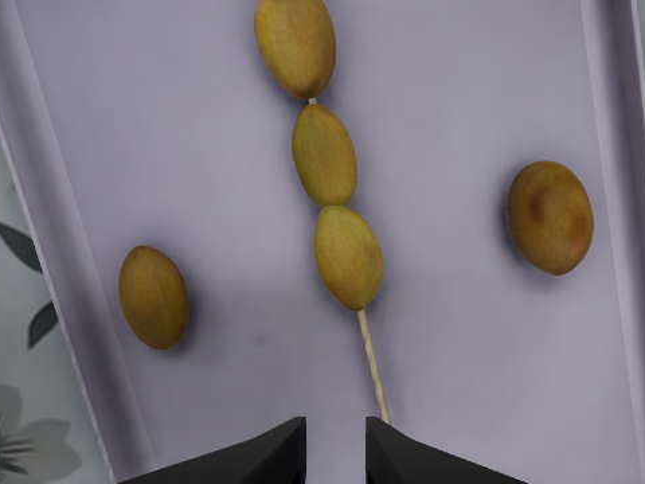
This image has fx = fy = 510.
- direct distance the wooden skewer @ (366, 338)–the point at (555, 278): 7.6 cm
- camera-to-olive @ (143, 284) distance: 17.9 cm
- viewer distance to the wooden skewer @ (366, 338): 18.8 cm
- Euclidean distance the point at (175, 145) to the olive @ (143, 284): 5.1 cm
- the point at (175, 145) camera distance: 19.0 cm
- 3D dist the point at (262, 354) to the point at (217, 331): 2.0 cm
- the point at (217, 331) range from camera: 20.2 cm
